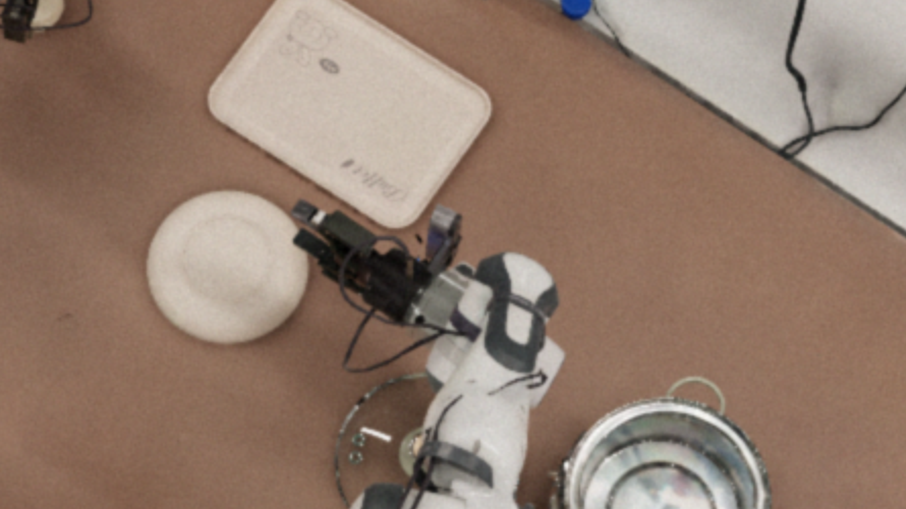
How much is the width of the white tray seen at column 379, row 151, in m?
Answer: 0.22
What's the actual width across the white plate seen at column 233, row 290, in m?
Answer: 0.20
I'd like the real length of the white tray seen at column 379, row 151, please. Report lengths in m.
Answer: 0.31
